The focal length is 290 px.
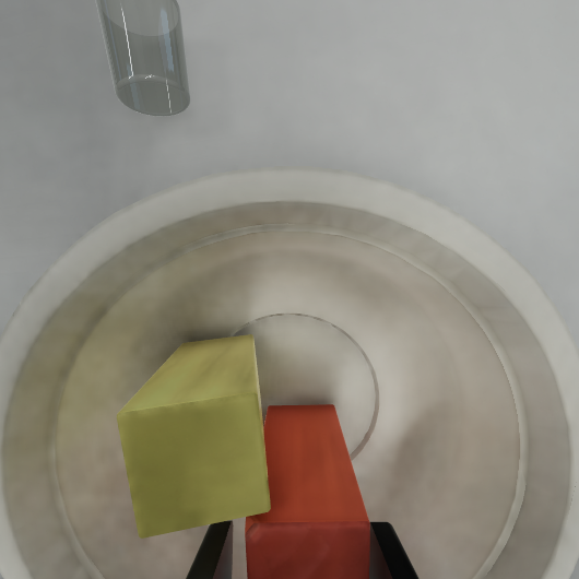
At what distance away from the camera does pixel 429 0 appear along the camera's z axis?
0.394ft

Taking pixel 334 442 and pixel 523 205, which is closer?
pixel 334 442

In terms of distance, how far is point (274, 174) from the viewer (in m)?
0.065

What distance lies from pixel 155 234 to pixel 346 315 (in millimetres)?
77

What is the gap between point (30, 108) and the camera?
12.4 centimetres

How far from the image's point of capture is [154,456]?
5.9cm

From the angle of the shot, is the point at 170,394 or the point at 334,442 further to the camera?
the point at 334,442

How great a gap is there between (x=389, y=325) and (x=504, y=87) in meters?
0.105

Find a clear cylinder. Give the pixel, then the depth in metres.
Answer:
(141, 59), 0.098 metres

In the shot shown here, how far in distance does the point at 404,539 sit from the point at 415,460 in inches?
1.09

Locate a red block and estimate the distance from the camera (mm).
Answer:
(322, 489), 73 mm

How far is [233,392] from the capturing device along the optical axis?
62mm

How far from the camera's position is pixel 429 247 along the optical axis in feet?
0.225

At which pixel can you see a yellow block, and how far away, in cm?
(166,432), 5.9 cm

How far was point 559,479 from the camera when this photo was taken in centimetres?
7.0

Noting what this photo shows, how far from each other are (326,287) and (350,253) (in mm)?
27

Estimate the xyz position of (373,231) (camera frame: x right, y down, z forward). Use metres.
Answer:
(0.020, -0.014, 0.072)

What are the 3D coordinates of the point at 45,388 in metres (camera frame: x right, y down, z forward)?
(-0.063, 0.026, 0.075)

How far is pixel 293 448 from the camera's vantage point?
0.299 ft

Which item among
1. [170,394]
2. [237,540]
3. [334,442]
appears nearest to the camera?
[170,394]
